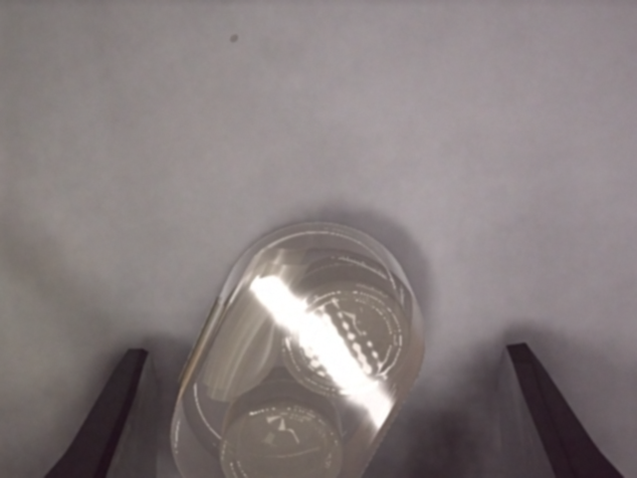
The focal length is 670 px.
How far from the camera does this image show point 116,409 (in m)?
0.123

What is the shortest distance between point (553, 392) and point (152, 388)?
8.0 centimetres

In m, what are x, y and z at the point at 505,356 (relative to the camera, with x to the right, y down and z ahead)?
(0.039, 0.024, 0.138)

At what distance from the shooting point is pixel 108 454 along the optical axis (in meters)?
0.114

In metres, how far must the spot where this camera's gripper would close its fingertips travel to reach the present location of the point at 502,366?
0.037

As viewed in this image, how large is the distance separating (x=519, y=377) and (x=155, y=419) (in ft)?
0.246

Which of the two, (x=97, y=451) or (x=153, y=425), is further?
(x=153, y=425)

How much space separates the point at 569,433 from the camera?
4.65 inches

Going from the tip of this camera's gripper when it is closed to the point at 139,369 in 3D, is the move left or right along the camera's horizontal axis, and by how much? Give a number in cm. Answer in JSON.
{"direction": "left", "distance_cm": 3.8}

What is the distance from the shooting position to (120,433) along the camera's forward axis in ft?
0.388

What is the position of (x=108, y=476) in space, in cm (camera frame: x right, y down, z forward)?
(-3.5, 4.0, 11.2)

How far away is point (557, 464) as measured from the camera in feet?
0.369

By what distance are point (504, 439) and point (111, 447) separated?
7.9cm

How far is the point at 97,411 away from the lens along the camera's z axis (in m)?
0.123

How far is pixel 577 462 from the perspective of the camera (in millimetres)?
113

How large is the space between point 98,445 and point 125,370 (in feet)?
0.060

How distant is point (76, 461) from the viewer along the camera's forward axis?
114 millimetres

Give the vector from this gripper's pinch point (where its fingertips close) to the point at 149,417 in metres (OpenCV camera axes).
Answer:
(-0.037, 0.004, -0.009)

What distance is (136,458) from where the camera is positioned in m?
0.128

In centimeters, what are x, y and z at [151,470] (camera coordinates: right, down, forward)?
(-3.4, 4.7, 13.7)
